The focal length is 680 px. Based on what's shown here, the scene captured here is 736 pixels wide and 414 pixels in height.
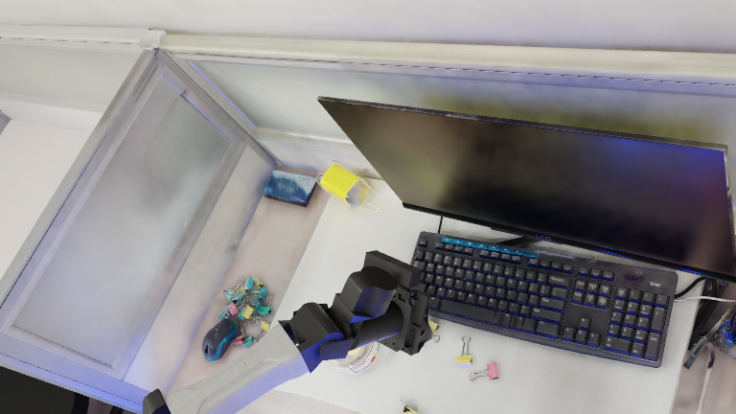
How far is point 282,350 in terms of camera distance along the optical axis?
90.6cm

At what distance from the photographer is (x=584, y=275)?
106.8cm

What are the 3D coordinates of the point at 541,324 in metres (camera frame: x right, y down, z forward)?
(0.275, 0.185, 1.068)

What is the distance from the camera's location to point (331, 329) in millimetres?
921

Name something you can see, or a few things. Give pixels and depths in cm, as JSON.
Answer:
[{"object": "black monitor", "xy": [455, 174], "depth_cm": 100.7}, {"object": "black keyboard", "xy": [545, 302], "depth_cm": 107.8}]

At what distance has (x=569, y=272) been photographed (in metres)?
1.080

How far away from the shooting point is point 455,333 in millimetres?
1153

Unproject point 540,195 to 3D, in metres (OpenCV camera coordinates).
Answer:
(0.241, -0.015, 0.943)

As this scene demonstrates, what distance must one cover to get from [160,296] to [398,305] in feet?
1.909

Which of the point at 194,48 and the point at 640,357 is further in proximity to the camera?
the point at 194,48

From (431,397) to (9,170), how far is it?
170.7 centimetres

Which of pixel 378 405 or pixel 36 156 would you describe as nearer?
pixel 378 405

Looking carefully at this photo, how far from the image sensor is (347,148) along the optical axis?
4.419ft

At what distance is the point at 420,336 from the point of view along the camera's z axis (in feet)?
3.467

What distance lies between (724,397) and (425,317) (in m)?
0.450

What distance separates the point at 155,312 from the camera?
138.0 cm

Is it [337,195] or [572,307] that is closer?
[572,307]

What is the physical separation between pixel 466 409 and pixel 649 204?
45.5 centimetres
